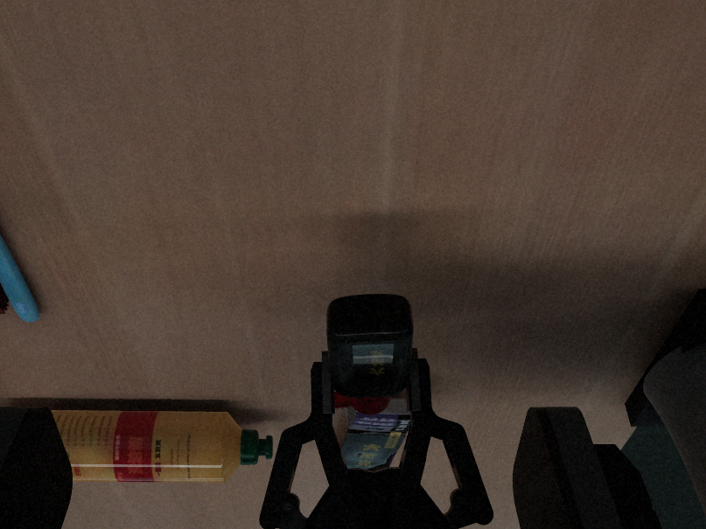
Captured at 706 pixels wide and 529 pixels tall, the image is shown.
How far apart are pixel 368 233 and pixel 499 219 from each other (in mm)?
80

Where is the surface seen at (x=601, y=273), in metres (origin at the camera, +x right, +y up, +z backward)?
(0.165, -0.006, -0.490)

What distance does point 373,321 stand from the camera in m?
0.394

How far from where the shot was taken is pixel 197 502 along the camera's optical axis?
0.810 m

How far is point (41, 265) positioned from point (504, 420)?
0.415 meters

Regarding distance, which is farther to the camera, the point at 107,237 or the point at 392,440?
the point at 392,440

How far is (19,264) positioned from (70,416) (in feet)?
0.615

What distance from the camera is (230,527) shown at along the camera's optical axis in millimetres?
880

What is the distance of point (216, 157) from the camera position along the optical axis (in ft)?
1.305

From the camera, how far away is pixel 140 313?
513mm

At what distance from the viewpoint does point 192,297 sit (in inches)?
19.67

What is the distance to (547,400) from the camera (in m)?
0.632

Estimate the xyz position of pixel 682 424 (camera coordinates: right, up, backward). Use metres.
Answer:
(0.238, -0.116, -0.531)

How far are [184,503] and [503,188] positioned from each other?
22.46 inches

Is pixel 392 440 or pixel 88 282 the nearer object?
pixel 88 282

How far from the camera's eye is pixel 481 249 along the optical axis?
18.38 inches

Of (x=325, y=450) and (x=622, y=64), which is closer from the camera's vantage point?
(x=622, y=64)
